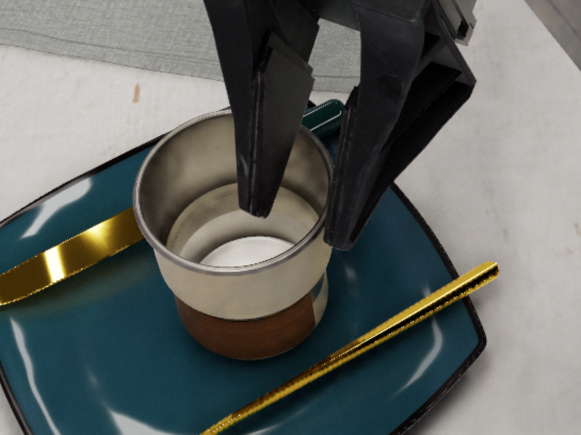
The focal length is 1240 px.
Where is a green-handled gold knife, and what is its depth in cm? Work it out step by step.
Position in the image: (125, 235)
Edges: (41, 252), (56, 282)
Apparent size = √((56 - 41)² + (282 - 252)²) = 34 px
Real size ≈ 1.5 cm
Depth = focal length · real size / apparent size = 1240 · 1.5 / 34 = 54.7 cm
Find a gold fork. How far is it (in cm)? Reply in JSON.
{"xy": [421, 310], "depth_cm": 51.6}
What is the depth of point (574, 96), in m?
0.615
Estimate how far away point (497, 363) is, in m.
0.527
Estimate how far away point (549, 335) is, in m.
0.534
